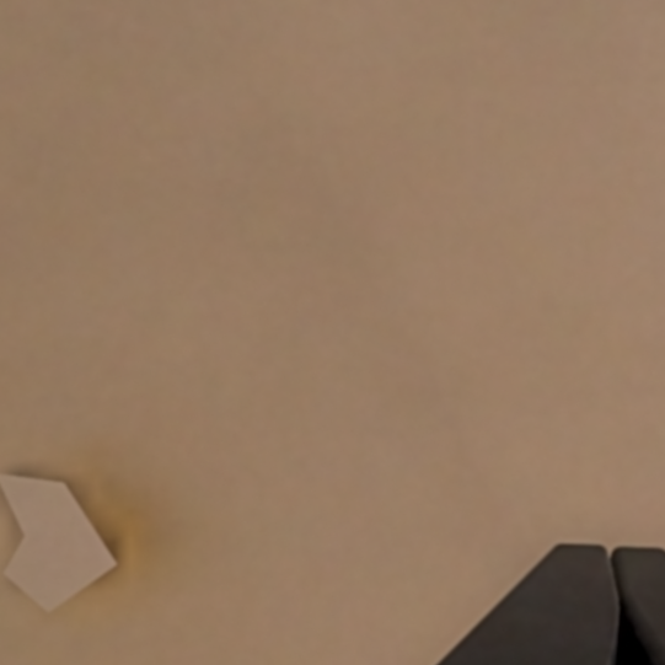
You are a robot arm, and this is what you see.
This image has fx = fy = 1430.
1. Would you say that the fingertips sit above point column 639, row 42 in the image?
No.
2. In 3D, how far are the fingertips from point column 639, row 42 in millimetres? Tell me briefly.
Point column 639, row 42 is located 86 mm from the end effector's fingertips.
